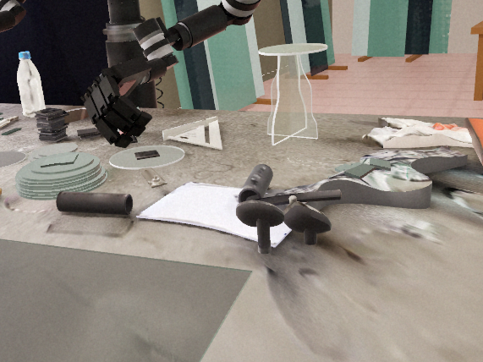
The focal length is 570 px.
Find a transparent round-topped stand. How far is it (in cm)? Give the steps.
Location: (296, 91)
Endpoints: (292, 44), (302, 137)
Span in pixels = √((302 − 292)² + (137 − 44)²) = 94 px
Real span ≈ 21.3 cm
Depth = focal length × real span / span in pixels = 570 × 21.3 / 94 = 129.2 cm
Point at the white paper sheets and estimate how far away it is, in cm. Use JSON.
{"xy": [192, 194], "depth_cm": 103.6}
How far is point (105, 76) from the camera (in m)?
1.227
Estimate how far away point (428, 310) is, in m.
0.641
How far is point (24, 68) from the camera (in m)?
1.772
